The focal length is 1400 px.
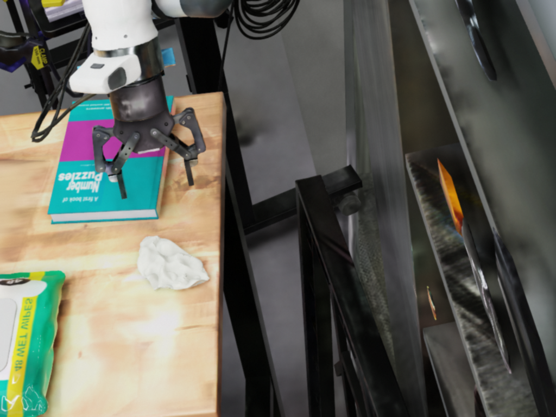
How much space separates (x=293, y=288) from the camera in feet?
10.235

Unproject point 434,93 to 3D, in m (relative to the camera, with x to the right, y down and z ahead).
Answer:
(0.196, -0.145, 1.758)

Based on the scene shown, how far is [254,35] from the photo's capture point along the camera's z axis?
146.63 inches

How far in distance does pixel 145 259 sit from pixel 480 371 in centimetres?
55.6

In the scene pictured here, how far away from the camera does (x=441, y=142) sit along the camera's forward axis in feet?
5.982

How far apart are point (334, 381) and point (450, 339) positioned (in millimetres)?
882

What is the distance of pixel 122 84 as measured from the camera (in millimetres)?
1809

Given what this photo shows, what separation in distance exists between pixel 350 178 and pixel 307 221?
0.923 m

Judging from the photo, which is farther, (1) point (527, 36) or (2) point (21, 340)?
(2) point (21, 340)

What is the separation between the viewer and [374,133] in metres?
2.220

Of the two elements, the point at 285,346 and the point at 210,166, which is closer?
the point at 210,166

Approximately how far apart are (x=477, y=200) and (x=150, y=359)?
1.547ft

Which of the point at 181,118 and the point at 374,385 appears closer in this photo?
the point at 181,118

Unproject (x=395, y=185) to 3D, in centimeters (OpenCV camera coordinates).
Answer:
(17.2, -3.3, 205.5)

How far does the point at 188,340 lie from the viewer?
184.6cm

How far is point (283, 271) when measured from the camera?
124.31 inches

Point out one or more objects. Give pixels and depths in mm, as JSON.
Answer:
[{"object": "crumpled white tissue", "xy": [165, 274], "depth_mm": 1914}]

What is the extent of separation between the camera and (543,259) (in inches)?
47.43
